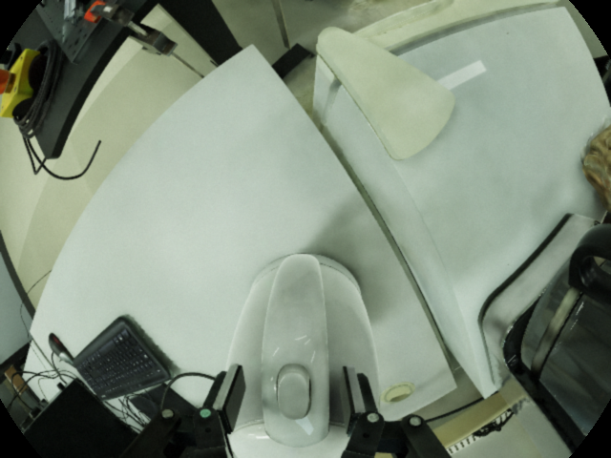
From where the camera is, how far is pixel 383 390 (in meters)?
0.38

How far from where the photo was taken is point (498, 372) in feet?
0.59

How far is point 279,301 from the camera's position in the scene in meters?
0.12

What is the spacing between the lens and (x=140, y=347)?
349 millimetres

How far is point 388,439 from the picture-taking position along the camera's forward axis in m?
0.07

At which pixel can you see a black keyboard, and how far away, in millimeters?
(103,360), 371 millimeters

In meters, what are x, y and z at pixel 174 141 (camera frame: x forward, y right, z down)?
(0.287, -0.184, -0.122)

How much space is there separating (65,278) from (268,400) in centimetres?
59.0

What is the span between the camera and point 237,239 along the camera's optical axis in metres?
0.32

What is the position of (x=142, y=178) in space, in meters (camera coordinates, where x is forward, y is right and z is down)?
(0.299, -0.244, -0.075)

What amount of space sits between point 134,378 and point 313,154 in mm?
590

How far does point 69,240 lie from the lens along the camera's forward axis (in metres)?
0.33

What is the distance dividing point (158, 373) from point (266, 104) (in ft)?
1.70

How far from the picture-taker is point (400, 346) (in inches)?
14.03

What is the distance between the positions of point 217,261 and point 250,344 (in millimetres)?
185

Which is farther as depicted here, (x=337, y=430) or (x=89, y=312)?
(x=89, y=312)

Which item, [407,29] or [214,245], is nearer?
[407,29]

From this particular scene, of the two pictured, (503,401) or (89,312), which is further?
(89,312)
